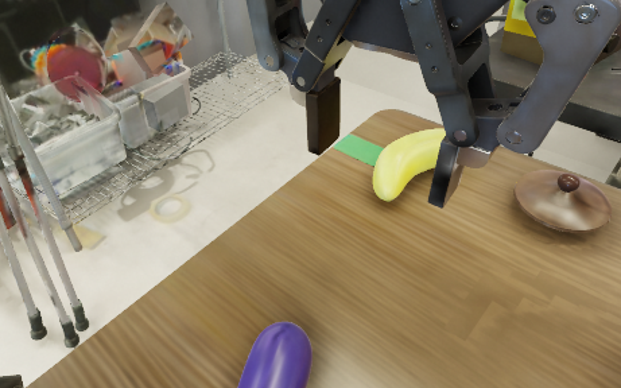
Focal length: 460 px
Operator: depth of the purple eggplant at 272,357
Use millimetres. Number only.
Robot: 222
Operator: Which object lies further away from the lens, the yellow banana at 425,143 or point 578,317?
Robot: yellow banana at 425,143
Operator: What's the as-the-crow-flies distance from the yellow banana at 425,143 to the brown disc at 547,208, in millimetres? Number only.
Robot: 86
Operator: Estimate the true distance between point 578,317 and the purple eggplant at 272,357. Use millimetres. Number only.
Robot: 168
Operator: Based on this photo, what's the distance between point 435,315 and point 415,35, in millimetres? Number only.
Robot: 166
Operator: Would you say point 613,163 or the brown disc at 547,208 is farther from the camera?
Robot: point 613,163
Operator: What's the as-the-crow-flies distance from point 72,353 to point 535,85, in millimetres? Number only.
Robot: 264
